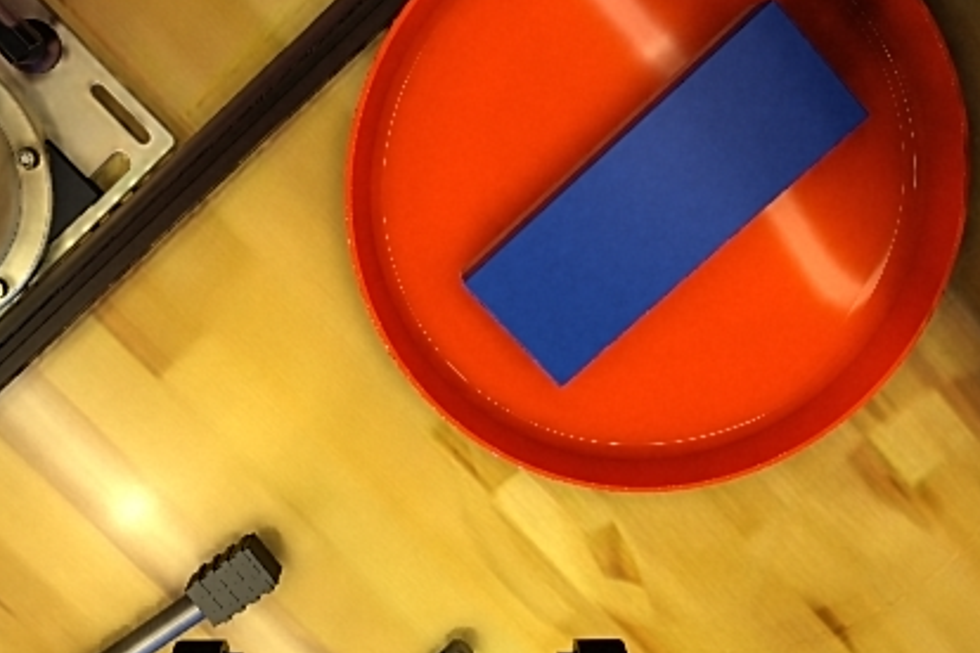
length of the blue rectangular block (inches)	6.3
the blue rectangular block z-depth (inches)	14.3
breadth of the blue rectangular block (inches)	2.5
